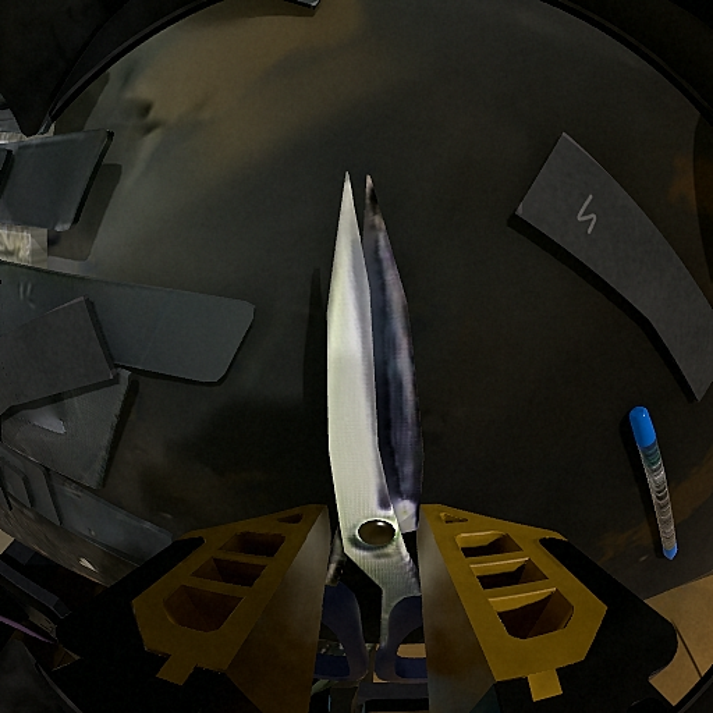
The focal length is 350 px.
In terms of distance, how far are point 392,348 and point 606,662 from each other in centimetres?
6.4

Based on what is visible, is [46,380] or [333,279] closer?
[333,279]

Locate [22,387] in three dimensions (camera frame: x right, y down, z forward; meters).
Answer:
(-0.120, 0.011, 0.087)

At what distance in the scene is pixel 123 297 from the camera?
0.280ft

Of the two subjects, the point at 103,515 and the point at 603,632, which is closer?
the point at 603,632

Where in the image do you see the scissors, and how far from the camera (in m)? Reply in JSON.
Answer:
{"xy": [368, 307], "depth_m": 0.065}

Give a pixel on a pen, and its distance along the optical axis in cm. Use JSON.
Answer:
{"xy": [653, 476], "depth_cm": 10.0}

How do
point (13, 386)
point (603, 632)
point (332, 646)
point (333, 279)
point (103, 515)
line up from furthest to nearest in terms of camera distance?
point (332, 646)
point (103, 515)
point (13, 386)
point (333, 279)
point (603, 632)

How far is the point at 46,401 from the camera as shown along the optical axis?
0.319ft

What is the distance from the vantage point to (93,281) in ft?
0.271

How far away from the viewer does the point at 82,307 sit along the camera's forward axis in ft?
0.262

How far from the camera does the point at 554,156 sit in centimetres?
7.2

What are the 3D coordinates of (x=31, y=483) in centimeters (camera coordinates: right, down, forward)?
(-16.8, 6.6, 12.0)

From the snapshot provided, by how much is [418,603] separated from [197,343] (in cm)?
10.1

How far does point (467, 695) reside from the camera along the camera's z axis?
3.1cm

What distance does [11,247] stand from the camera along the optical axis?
0.260 feet

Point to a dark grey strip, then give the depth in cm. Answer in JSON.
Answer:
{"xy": [599, 243], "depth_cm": 7.8}

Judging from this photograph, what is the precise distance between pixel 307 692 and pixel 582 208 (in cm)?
13.8

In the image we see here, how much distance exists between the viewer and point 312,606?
0.214 ft
